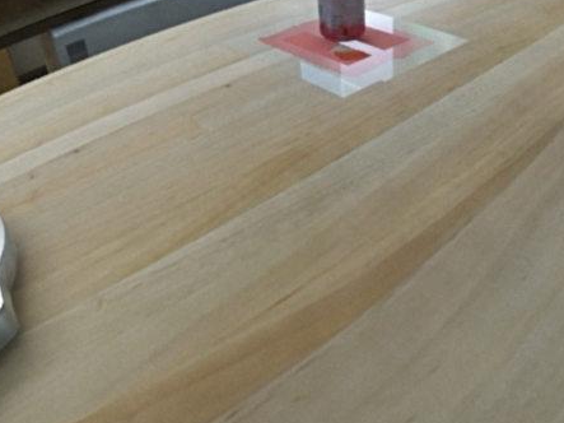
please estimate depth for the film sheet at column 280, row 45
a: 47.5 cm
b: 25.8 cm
a
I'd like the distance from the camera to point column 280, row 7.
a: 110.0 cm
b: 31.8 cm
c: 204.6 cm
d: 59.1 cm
d
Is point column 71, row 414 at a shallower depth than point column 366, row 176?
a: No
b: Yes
b
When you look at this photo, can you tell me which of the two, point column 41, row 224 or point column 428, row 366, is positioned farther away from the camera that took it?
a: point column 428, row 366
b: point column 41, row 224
b
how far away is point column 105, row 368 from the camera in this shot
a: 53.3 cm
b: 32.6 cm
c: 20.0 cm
c
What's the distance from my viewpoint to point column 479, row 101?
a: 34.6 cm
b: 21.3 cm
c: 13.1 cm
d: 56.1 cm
a
